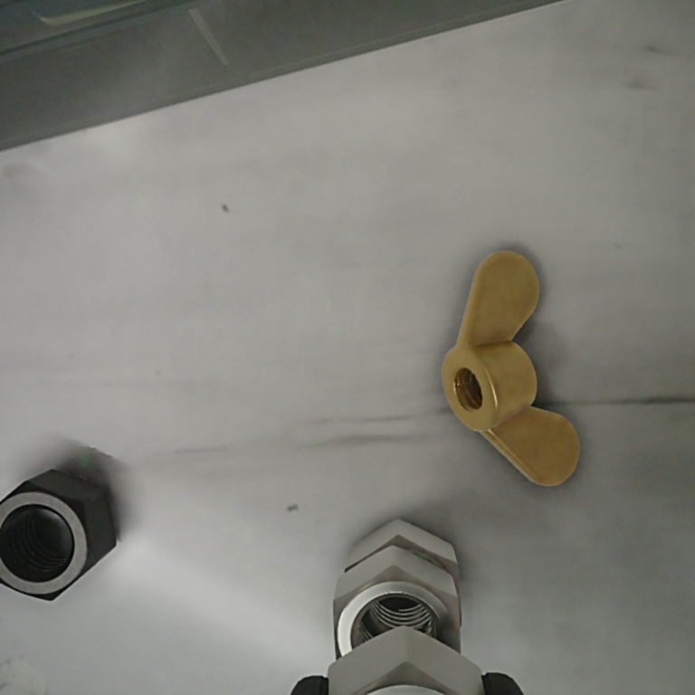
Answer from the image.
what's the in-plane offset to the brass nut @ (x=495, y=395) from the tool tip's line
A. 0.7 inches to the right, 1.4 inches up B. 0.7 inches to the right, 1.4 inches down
A.
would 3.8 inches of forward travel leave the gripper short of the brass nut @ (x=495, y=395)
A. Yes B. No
B.
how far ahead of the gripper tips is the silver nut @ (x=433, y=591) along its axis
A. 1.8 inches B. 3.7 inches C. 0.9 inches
C.
